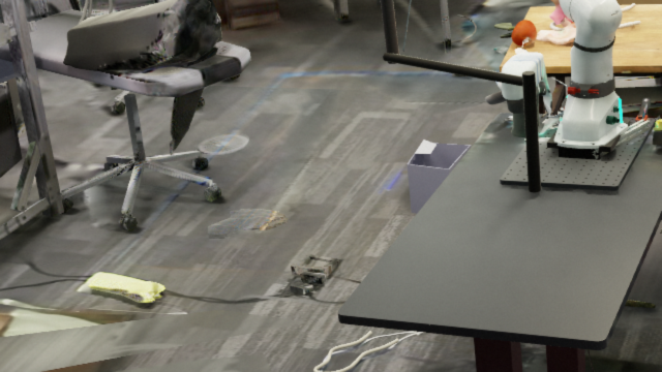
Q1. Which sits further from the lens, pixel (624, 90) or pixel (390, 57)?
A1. pixel (624, 90)

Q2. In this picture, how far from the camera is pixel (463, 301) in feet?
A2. I'd estimate 9.7 ft.

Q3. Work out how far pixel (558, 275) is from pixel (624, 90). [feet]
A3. It's about 6.9 ft.

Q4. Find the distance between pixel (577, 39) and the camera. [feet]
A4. I'd say 11.5 ft.

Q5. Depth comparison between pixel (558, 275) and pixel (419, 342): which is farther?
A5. It's pixel (419, 342).

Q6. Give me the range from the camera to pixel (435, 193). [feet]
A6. Roughly 11.5 ft from the viewpoint.

